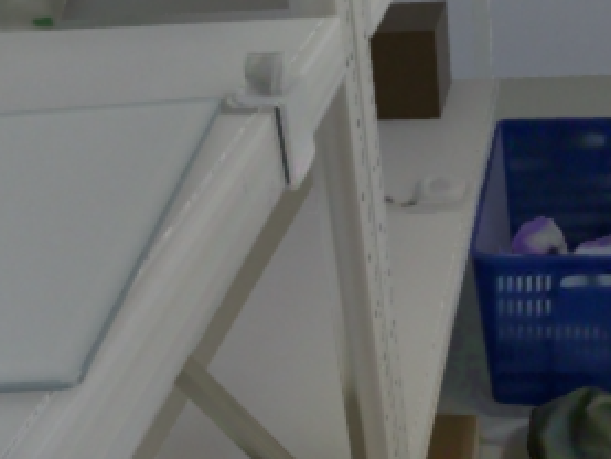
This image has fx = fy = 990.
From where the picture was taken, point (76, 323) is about 40 centimeters away.
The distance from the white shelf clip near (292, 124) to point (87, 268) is 21 centimeters.
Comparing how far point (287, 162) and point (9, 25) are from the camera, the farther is point (9, 25).
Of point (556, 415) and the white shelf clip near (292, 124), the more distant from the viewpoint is point (556, 415).
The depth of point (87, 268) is 44 centimeters.
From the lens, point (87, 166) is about 54 centimeters away.
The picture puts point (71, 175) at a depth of 53 centimeters.
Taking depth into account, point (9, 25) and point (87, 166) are 42 centimeters apart.
